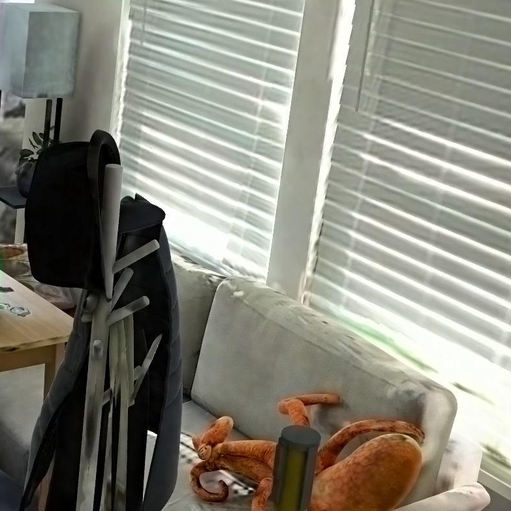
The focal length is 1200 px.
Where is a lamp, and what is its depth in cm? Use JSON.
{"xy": [40, 39], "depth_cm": 432.0}
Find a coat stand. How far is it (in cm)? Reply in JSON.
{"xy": [85, 482], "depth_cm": 204.6}
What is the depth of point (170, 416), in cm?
208.7
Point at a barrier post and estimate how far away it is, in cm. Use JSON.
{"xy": [286, 496], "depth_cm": 213.3}
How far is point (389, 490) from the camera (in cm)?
270.1
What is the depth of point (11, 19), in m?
4.37
